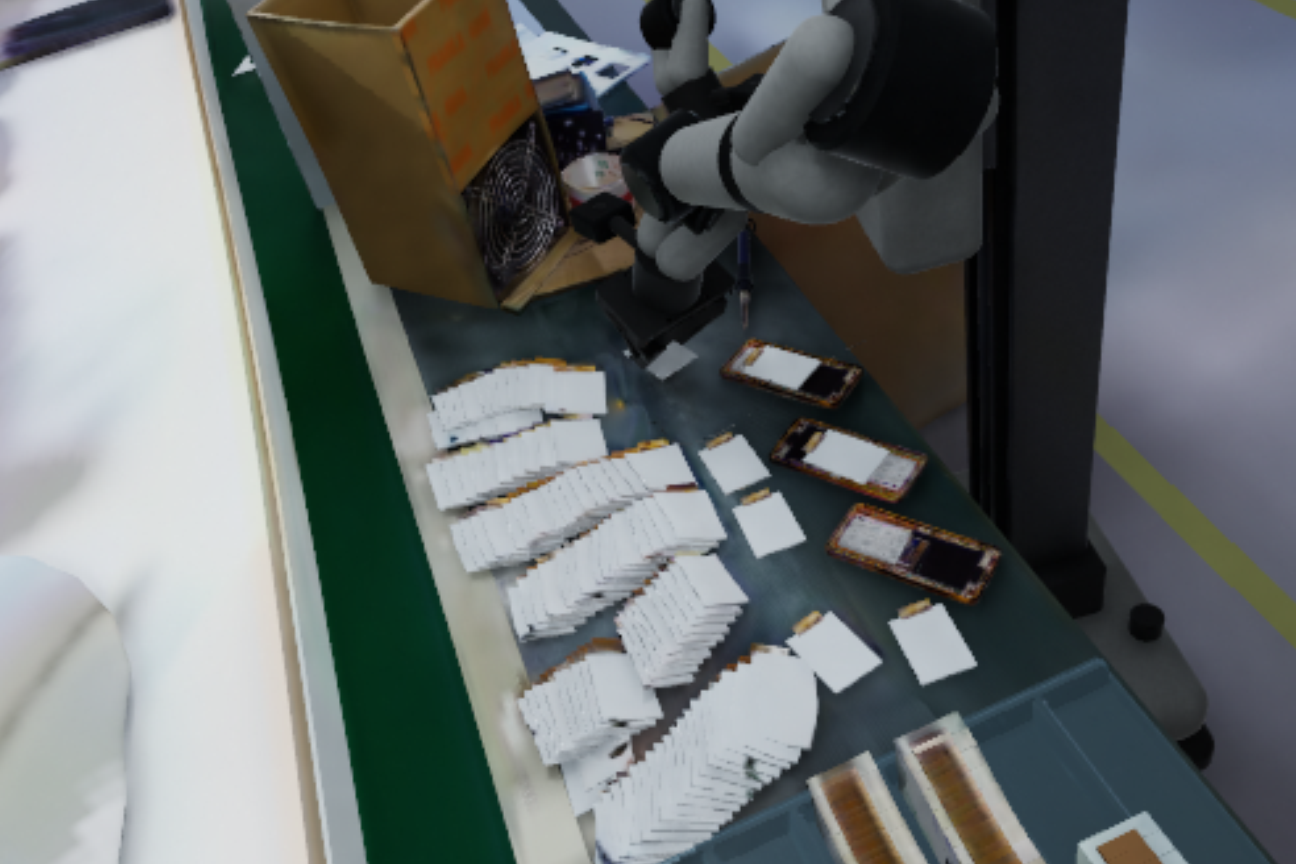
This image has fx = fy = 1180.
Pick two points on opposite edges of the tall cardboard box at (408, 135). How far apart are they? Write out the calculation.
Physical span ≈ 22.6 cm
Opposite edges: (318, 164), (536, 96)
Span in pixels = √((536 - 318)² + (164 - 96)²) = 228 px
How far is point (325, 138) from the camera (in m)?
1.143
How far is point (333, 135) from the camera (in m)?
1.133
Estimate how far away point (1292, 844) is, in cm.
142.8
